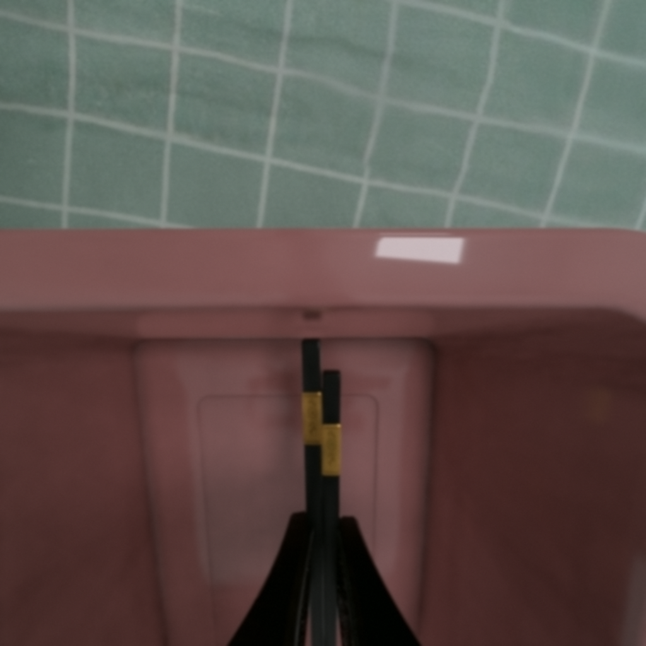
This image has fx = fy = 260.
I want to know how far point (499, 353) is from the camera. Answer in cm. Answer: The camera is 10.0 cm from point (499, 353).
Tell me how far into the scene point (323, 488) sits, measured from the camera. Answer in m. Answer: The camera is 0.091 m from point (323, 488).
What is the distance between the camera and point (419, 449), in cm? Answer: Maybe 14.5 cm.
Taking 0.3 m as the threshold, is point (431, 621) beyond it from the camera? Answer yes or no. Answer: No
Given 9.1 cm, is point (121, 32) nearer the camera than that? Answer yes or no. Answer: No
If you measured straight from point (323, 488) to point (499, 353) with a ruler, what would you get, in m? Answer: Roughly 0.082 m in a straight line.
